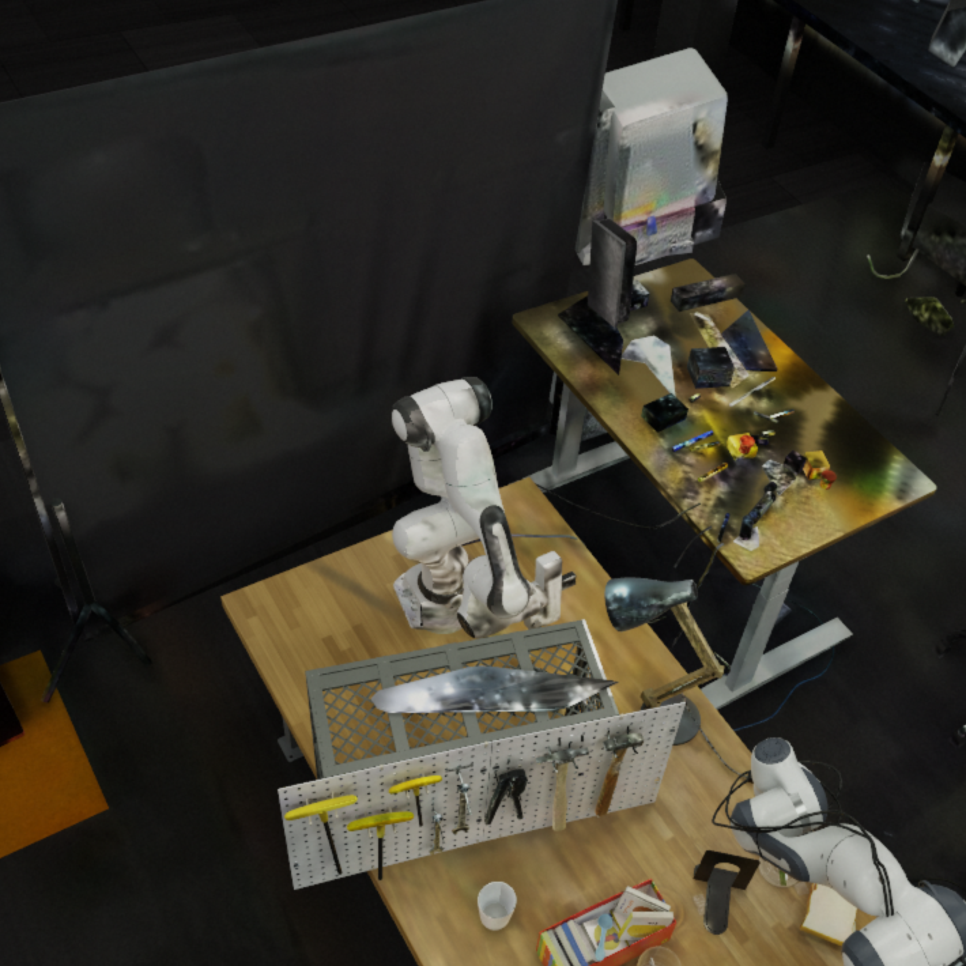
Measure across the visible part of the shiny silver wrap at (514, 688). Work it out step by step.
True span ≈ 46.3 cm
Edge pixels: (378, 690), (610, 687)
Apparent span = √((610 - 378)² + (690 - 687)²) = 232 px
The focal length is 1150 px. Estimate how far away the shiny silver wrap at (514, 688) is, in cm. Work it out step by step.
Depth = focal length × true span / apparent span = 1150 × 46.3 / 232 = 229.5 cm
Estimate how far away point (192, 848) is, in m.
3.163
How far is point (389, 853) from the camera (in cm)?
241.9
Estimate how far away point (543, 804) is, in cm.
248.0
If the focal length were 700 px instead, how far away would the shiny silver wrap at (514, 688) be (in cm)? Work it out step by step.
Depth = focal length × true span / apparent span = 700 × 46.3 / 232 = 139.7 cm
